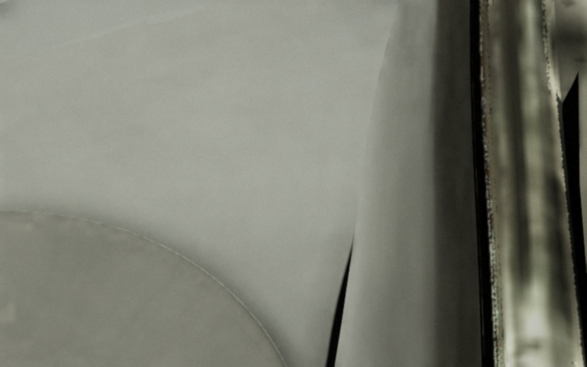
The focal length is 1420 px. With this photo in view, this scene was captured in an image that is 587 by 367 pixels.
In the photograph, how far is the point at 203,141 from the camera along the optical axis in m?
0.44

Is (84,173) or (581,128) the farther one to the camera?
(84,173)

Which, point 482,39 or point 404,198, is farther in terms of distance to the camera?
point 404,198

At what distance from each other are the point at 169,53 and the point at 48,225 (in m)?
0.10

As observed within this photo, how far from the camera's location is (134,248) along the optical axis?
1.268 ft

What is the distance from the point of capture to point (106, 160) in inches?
17.08

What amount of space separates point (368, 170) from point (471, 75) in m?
0.10

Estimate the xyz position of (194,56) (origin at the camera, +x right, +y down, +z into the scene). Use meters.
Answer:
(-0.032, -0.041, 0.464)

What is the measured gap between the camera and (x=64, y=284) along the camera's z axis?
38.6cm

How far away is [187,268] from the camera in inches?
15.00

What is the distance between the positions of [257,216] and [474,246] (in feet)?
0.79

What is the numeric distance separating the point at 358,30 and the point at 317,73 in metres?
0.02

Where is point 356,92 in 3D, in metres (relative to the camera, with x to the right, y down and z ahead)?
(0.020, -0.029, 0.452)

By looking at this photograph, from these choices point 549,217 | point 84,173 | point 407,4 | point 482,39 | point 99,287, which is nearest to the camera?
point 549,217

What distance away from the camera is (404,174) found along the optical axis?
22.1 centimetres

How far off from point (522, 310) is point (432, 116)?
0.05 metres

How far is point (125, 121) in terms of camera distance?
44.5 centimetres

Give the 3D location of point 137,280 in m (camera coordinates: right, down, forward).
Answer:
(-0.042, 0.026, 0.383)

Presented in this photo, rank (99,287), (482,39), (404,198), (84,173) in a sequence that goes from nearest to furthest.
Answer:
(482,39)
(404,198)
(99,287)
(84,173)

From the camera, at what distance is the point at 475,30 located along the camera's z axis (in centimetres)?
19.9

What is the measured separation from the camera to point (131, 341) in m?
0.38
